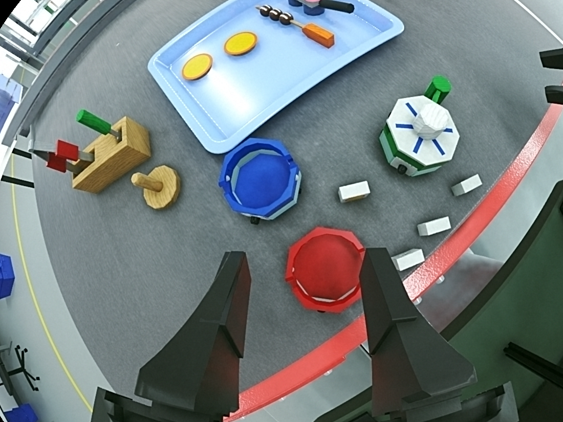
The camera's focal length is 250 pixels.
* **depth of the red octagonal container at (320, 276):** 25.1cm
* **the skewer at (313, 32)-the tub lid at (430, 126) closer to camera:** The tub lid
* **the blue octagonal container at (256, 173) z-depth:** 27.8cm
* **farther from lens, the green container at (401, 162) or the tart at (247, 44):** The tart
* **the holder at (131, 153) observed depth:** 29.5cm
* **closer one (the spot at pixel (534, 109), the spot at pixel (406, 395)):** The spot at pixel (406, 395)
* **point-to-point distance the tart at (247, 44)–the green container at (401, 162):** 28.0cm
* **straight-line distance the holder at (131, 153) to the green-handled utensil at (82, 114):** 9.7cm
